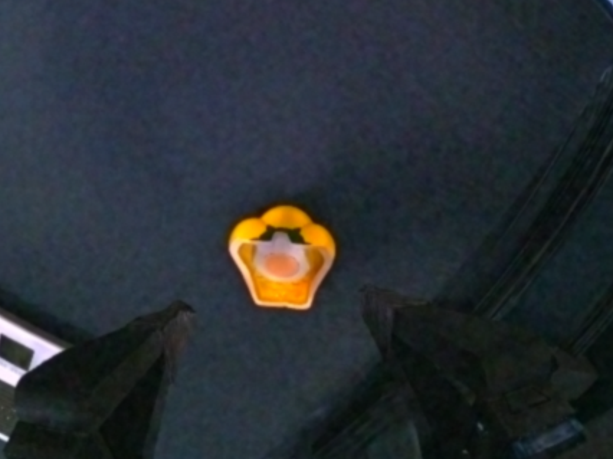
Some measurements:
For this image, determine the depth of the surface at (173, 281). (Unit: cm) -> around 20.9 centimetres
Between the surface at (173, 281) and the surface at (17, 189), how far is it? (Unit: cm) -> around 10.2 centimetres
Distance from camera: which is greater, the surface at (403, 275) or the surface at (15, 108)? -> the surface at (403, 275)
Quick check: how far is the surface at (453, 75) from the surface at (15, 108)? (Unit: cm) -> around 21.6 centimetres
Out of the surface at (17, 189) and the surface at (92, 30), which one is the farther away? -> the surface at (17, 189)
